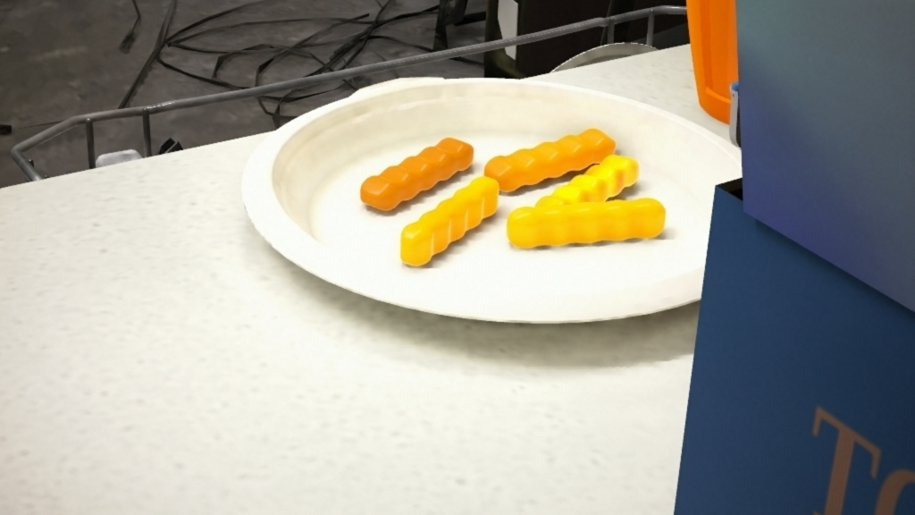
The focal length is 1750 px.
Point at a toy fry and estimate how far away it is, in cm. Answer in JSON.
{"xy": [539, 163], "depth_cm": 60.5}
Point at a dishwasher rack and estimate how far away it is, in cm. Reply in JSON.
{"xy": [127, 156], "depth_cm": 101.5}
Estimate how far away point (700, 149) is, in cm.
61.3
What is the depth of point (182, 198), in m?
0.59
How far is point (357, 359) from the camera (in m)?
0.51
